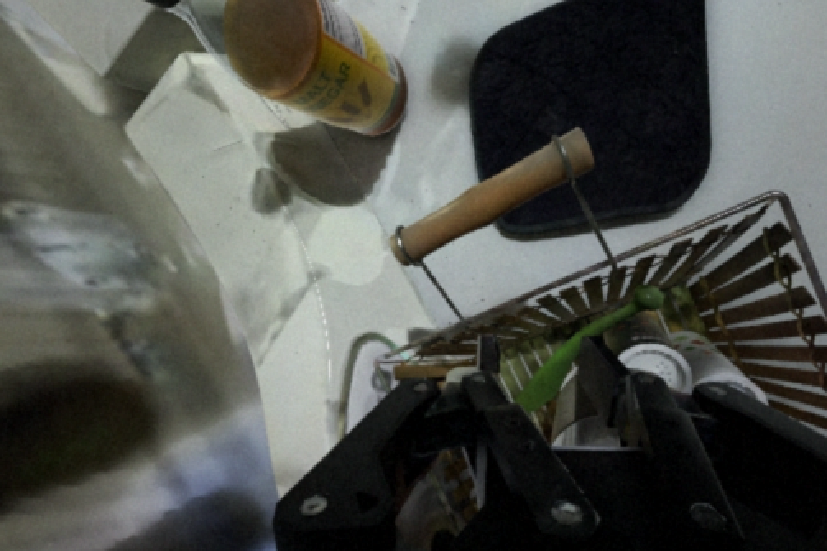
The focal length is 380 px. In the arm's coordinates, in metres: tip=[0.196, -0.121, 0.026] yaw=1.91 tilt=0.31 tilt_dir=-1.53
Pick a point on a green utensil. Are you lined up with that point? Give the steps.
Green utensil: at (543, 379)
Spot straight below the gripper: (555, 306)
Gap right in the picture ≈ -0.008 m
Gap up in the picture ≈ -0.074 m
Picture right, in the arm's axes = (cos(yaw), sin(yaw)) = (cos(1.91), sin(1.91)) = (-0.333, 0.943)
Picture up, in the arm's axes = (-sin(yaw), cos(yaw)) = (-0.943, -0.333)
Move = gap right × picture right + gap up × picture up = -0.008 × (-0.333, 0.943) + (-0.074) × (-0.943, -0.333) = (0.072, 0.017) m
Target = tip + move = (0.196, -0.121) + (0.072, 0.017) = (0.268, -0.104) m
Distance to move = √(0.072² + 0.017²) = 0.074 m
Lined up (within 0.02 m)? 0.074 ≥ 0.02, so no
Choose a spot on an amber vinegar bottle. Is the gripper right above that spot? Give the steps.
Amber vinegar bottle: at (300, 33)
Spot straight below the gripper: (555, 306)
Gap right in the picture ≈ -0.136 m
Gap up in the picture ≈ 0.152 m
Picture right, in the arm's axes = (cos(yaw), sin(yaw)) = (cos(1.91), sin(1.91)) = (-0.333, 0.943)
Picture up, in the arm's axes = (-sin(yaw), cos(yaw)) = (-0.943, -0.333)
Move = gap right × picture right + gap up × picture up = -0.136 × (-0.333, 0.943) + 0.152 × (-0.943, -0.333) = (-0.098, -0.179) m
Target = tip + move = (0.196, -0.121) + (-0.098, -0.179) = (0.098, -0.300) m
Distance to move = √((-0.098)² + (-0.179)²) = 0.204 m
Lined up (within 0.02 m)? 0.204 ≥ 0.02, so no
